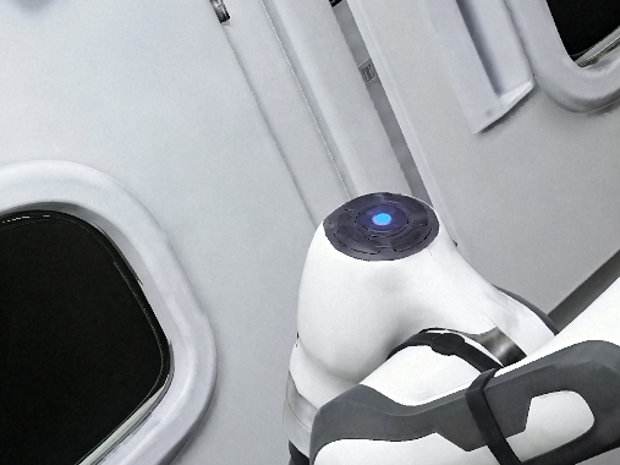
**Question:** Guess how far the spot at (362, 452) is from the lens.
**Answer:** About 1.66m

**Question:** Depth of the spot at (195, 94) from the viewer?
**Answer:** About 2.03m

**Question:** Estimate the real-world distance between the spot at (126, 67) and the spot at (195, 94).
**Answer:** About 0.06m

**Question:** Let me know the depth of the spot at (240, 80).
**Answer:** About 2.06m

